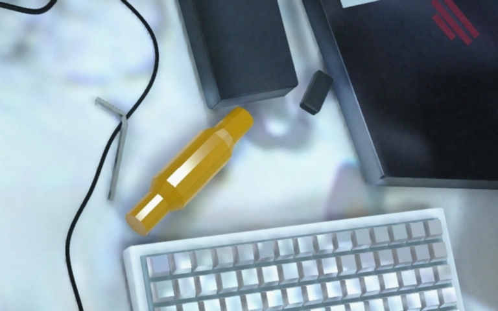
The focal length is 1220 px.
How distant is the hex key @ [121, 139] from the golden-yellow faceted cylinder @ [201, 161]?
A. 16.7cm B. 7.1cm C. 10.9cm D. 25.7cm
B

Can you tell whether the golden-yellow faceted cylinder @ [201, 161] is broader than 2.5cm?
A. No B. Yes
B

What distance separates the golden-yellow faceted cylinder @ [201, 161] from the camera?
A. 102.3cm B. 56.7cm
A

